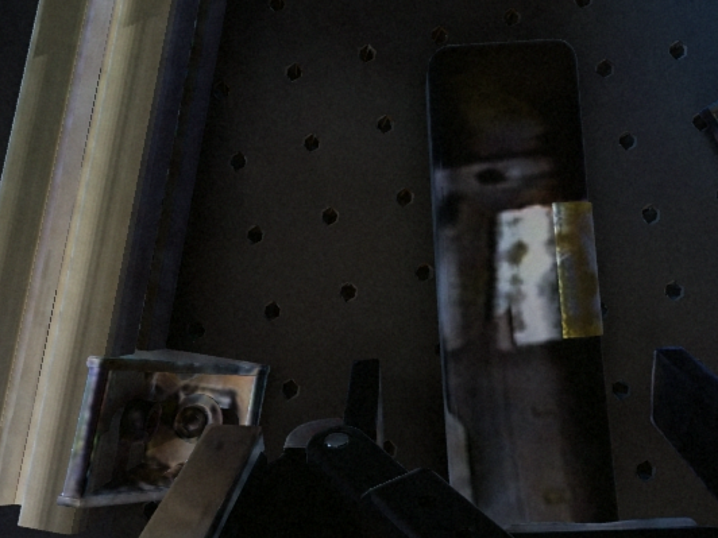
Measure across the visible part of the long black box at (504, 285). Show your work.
Real size: about 4.4 cm
Edges: (437, 292), (597, 277)
Size in pixels = sqrt((597 - 437)^2 + (292 - 277)^2) = 161 px
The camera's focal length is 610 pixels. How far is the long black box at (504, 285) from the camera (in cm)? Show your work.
Depth = focal length * real size / size in pixels = 610 * 4.4 / 161 = 16.7 cm
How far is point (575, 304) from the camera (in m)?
0.164
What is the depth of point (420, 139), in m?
0.201
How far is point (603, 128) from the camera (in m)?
0.200
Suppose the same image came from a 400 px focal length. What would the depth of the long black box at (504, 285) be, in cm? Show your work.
Depth = focal length * real size / size in pixels = 400 * 4.4 / 161 = 10.9 cm
